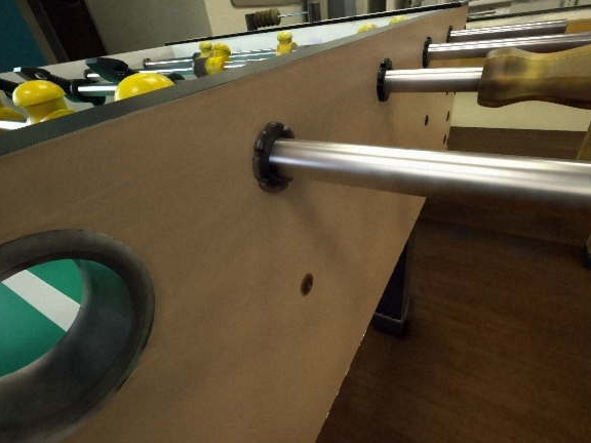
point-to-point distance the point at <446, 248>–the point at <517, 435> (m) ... 0.682
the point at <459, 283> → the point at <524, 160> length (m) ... 1.156
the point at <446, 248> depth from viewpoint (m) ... 1.238
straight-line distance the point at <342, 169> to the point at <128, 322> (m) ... 0.082
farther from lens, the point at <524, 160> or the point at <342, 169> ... point at <342, 169>
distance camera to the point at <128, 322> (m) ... 0.087
